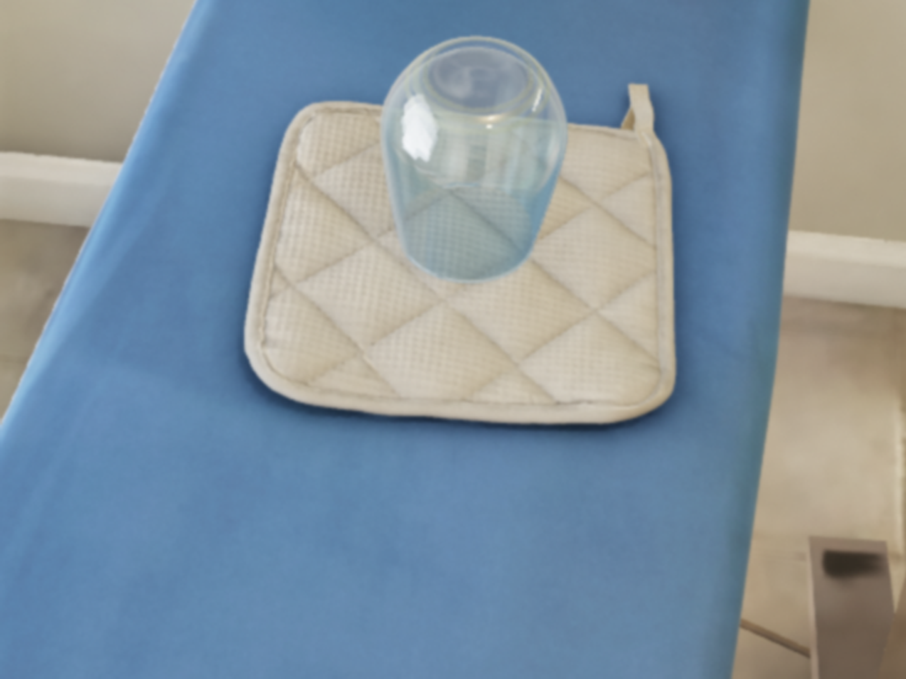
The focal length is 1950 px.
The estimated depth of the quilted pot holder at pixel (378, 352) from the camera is 93 centimetres.
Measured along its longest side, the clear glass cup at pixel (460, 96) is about 12 centimetres.
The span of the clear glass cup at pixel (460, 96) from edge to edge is 9 centimetres.
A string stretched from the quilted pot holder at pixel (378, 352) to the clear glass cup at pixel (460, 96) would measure 13 centimetres.
